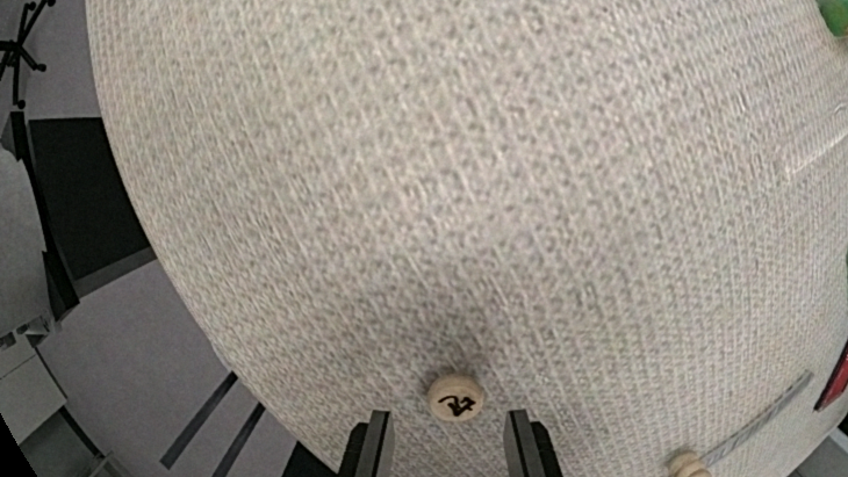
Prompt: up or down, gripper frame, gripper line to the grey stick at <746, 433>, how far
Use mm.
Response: 115mm down

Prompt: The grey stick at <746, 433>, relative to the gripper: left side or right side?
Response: Right

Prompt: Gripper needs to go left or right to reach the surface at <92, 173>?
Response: Left

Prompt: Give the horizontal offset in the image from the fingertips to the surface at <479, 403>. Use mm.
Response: 13mm right

